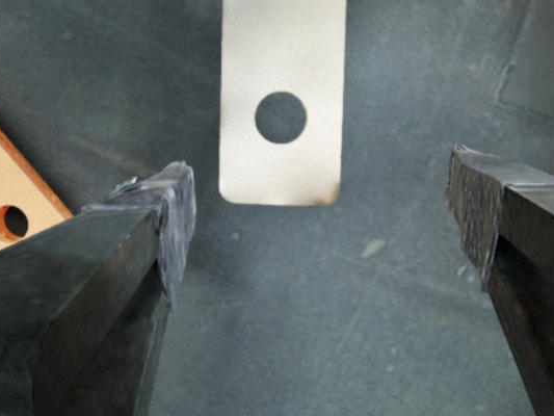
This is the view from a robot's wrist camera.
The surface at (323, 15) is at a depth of 6.6 inches.
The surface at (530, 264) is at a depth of 4.9 inches.
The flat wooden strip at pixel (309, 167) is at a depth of 6.7 inches.
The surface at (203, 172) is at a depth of 9.7 inches.
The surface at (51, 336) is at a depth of 2.9 inches.
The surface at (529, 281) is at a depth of 4.8 inches.
